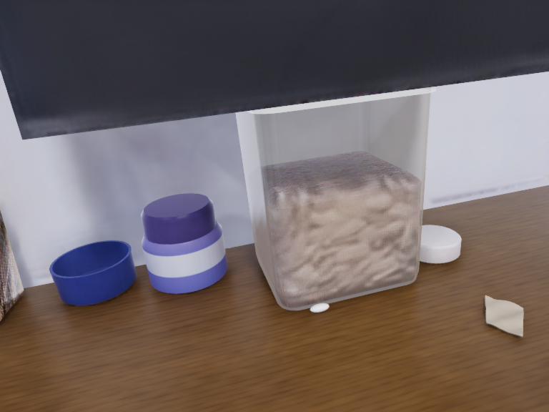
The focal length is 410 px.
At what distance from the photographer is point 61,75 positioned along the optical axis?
0.157 meters

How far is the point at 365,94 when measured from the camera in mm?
173

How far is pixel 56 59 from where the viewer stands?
6.09 inches

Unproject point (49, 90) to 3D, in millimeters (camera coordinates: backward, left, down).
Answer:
(-158, 87, -45)

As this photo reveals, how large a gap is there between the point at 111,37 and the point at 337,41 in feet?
0.289

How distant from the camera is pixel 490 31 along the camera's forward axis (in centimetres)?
17.0

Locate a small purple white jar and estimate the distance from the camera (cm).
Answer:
[188, 258], 26.3 cm

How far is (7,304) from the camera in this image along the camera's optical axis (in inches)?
10.54

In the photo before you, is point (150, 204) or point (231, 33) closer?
point (231, 33)

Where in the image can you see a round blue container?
(98, 260)

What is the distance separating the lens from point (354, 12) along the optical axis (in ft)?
0.528

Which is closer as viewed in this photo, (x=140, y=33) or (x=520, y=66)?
(x=140, y=33)

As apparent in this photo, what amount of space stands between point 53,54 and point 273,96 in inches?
3.37

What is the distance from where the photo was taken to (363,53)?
0.548 ft

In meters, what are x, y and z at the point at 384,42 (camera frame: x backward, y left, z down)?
(-0.166, -0.045, -0.067)

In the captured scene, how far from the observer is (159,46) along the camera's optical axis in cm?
15.7

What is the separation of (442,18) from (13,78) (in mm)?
171

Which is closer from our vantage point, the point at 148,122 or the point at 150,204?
the point at 148,122

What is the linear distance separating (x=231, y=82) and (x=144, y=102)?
36mm
